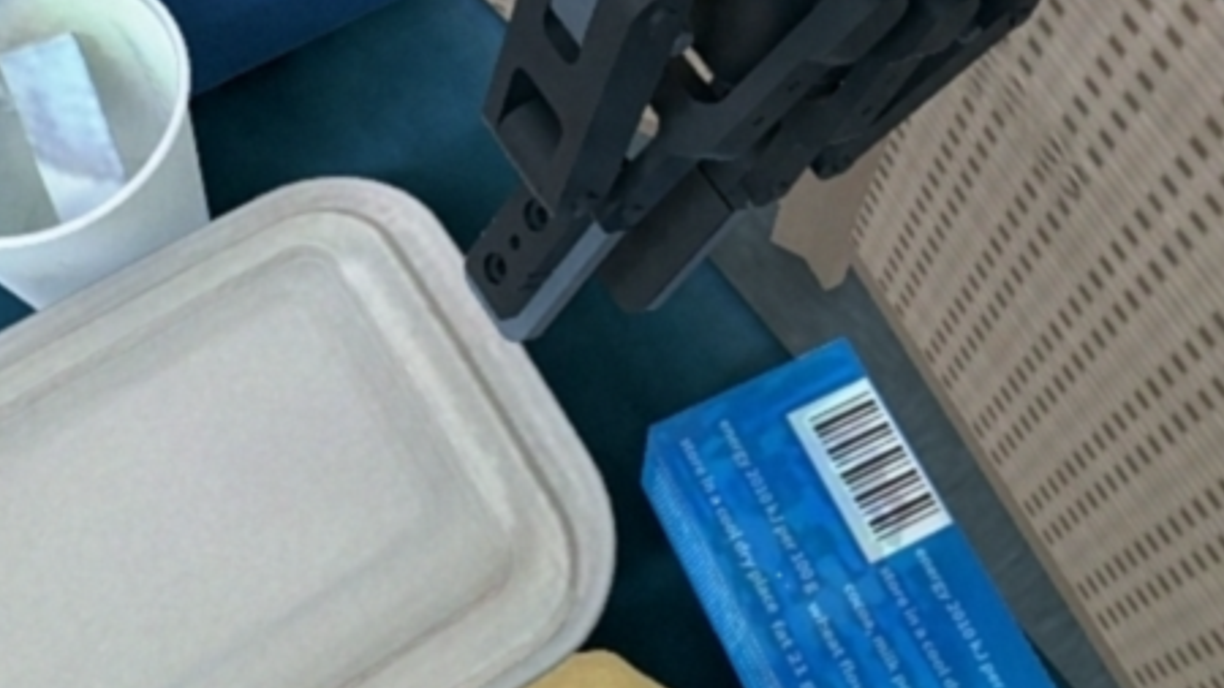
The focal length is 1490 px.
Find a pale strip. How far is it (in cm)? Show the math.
Position in the image: (39, 82)
Endpoints: (27, 138), (102, 108)
Size in pixels = sqrt((102 - 27)^2 + (138 - 108)^2) = 81 px
Real size: about 2.0 cm
Depth = focal length * real size / size in pixels = 1490 * 2.0 / 81 = 36.8 cm
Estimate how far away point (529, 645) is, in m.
0.306
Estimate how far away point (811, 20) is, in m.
0.248
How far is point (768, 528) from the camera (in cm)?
32.8
